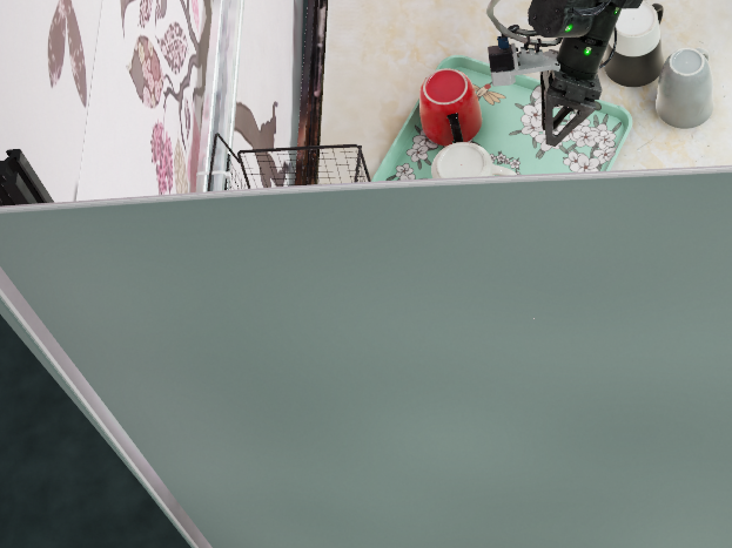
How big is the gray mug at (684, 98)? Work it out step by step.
Physical span ~ 12.0 cm
Opposite edges: (682, 48), (686, 128)
Span in the image = sqrt((686 - 682)**2 + (128 - 48)**2) = 80 px
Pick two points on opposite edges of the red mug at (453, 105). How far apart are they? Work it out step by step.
Physical span ~ 8.6 cm
Opposite edges: (419, 113), (478, 100)
Span in the image = sqrt((478 - 419)**2 + (113 - 100)**2) = 60 px
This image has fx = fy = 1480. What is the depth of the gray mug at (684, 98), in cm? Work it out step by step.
Distance = focal length * physical span / span in the image = 1480 * 12.0 / 80 = 222.0 cm
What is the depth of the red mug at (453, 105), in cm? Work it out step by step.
Distance = focal length * physical span / span in the image = 1480 * 8.6 / 60 = 212.1 cm
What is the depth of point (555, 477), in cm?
148.4
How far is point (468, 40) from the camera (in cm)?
224.6
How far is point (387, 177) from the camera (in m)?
2.136
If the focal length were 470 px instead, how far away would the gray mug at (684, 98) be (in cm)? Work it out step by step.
Distance = focal length * physical span / span in the image = 470 * 12.0 / 80 = 70.5 cm
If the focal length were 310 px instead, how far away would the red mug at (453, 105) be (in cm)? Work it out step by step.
Distance = focal length * physical span / span in the image = 310 * 8.6 / 60 = 44.4 cm
